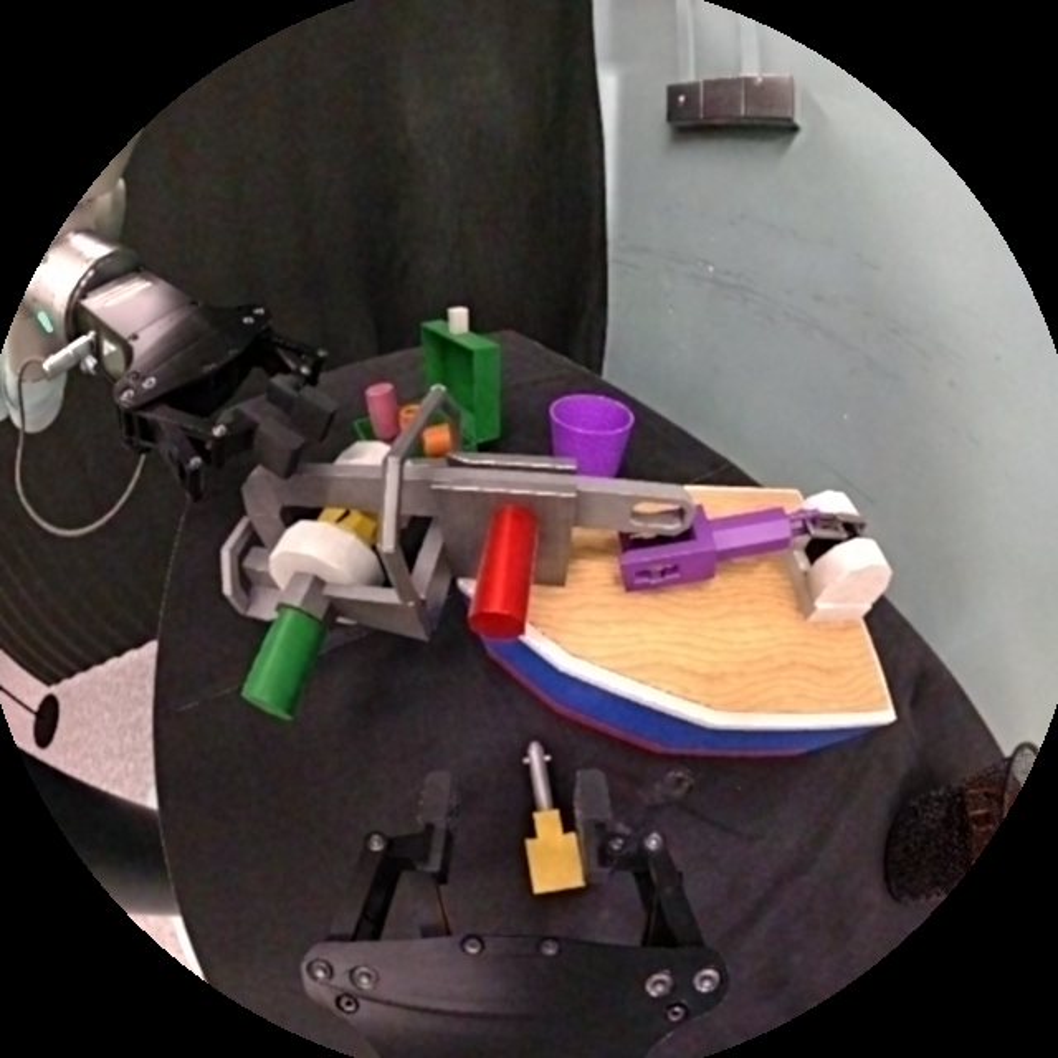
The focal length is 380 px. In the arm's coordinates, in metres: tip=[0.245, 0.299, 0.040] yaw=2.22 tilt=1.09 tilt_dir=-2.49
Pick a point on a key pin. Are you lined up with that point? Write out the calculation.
Key pin: at (551, 858)
Where the gripper would land if lowered vertically: (520, 811)
Error right in the image ~ 0.015 m
Error up in the image ~ -0.026 m
Image right, in the arm's axes = (cos(yaw), sin(yaw)) = (cos(2.22), sin(2.22)) = (-0.605, 0.797)
Image up, in the arm's axes = (-sin(yaw), cos(yaw)) = (-0.797, -0.605)
Move = error right * image right + error up * image up = 0.015 * (-0.605, 0.797) + (-0.026) * (-0.797, -0.605) = (0.012, 0.028) m
Target = tip + move = (0.245, 0.299) + (0.012, 0.028) = (0.257, 0.327) m
Length of the move = sqrt(0.012**2 + 0.028**2) = 0.030 m
Lined up (within 0.02 m)? 0.030 >= 0.02, so no
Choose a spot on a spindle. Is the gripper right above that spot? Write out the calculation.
Spindle: at (290, 658)
Where the gripper would land if lowered vertically: (520, 811)
Error right in the image ~ -0.079 m
Error up in the image ~ 0.033 m
Image right, in the arm's axes = (cos(yaw), sin(yaw)) = (cos(2.22), sin(2.22)) = (-0.605, 0.797)
Image up, in the arm's axes = (-sin(yaw), cos(yaw)) = (-0.797, -0.605)
Move = error right * image right + error up * image up = -0.079 * (-0.605, 0.797) + 0.033 * (-0.797, -0.605) = (0.021, -0.083) m
Target = tip + move = (0.245, 0.299) + (0.021, -0.083) = (0.266, 0.216) m
Length of the move = sqrt(0.021**2 + (-0.083)**2) = 0.086 m
Lined up (within 0.02 m)? 0.086 >= 0.02, so no
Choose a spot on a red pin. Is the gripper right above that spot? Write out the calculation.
Red pin: at (506, 610)
Where the gripper would land if lowered vertically: (520, 811)
Error right in the image ~ -0.002 m
Error up in the image ~ 0.044 m
Image right, in the arm's axes = (cos(yaw), sin(yaw)) = (cos(2.22), sin(2.22)) = (-0.605, 0.797)
Image up, in the arm's axes = (-sin(yaw), cos(yaw)) = (-0.797, -0.605)
Move = error right * image right + error up * image up = -0.002 * (-0.605, 0.797) + 0.044 * (-0.797, -0.605) = (-0.034, -0.028) m
Target = tip + move = (0.245, 0.299) + (-0.034, -0.028) = (0.211, 0.271) m
Length of the move = sqrt((-0.034)**2 + (-0.028)**2) = 0.044 m
Lined up (within 0.02 m)? 0.044 >= 0.02, so no
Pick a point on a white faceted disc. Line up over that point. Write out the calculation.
White faceted disc: at (313, 556)
Where the gripper would land if lowered vertically: (520, 811)
Error right in the image ~ -0.075 m
Error up in the image ~ 0.068 m
Image right, in the arm's axes = (cos(yaw), sin(yaw)) = (cos(2.22), sin(2.22)) = (-0.605, 0.797)
Image up, in the arm's axes = (-sin(yaw), cos(yaw)) = (-0.797, -0.605)
Move = error right * image right + error up * image up = -0.075 * (-0.605, 0.797) + 0.068 * (-0.797, -0.605) = (-0.009, -0.101) m
Target = tip + move = (0.245, 0.299) + (-0.009, -0.101) = (0.236, 0.198) m
Length of the move = sqrt((-0.009)**2 + (-0.101)**2) = 0.101 m
Lined up already (within 0.02 m)? 0.101 >= 0.02, so no
